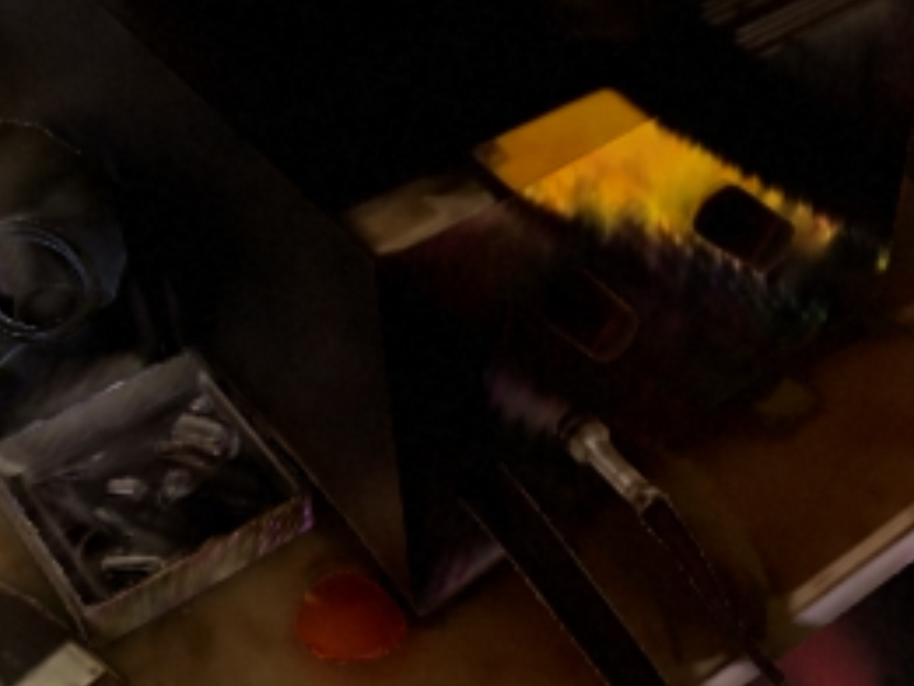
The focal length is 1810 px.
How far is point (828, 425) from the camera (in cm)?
57.1
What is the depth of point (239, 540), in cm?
52.0
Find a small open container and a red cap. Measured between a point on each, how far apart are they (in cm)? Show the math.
Small open container: pixel (78, 432), depth ≈ 55.4 cm
Red cap: pixel (351, 603), depth ≈ 51.5 cm
Difference in the image plane ≈ 10.0 cm
Depth difference = 55.4 − 51.5 = 3.9 cm
Total distance = √(difference in the image plane² + depth difference²) = √(10.0² + 3.9²) = 10.7 cm
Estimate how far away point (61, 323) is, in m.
0.532
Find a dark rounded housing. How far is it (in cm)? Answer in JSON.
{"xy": [54, 211], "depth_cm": 54.8}
